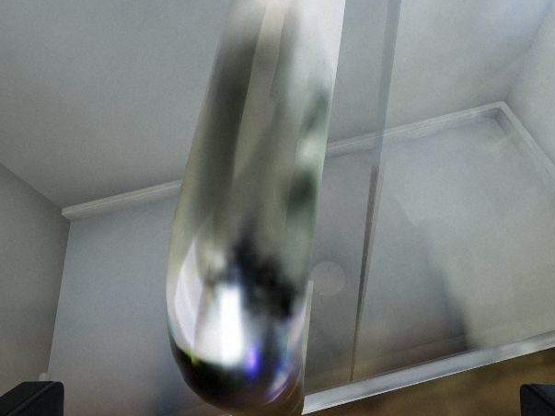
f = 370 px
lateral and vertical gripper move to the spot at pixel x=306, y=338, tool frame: right: 0.7 cm; down: 3.3 cm
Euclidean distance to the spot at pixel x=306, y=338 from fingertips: 13.6 cm
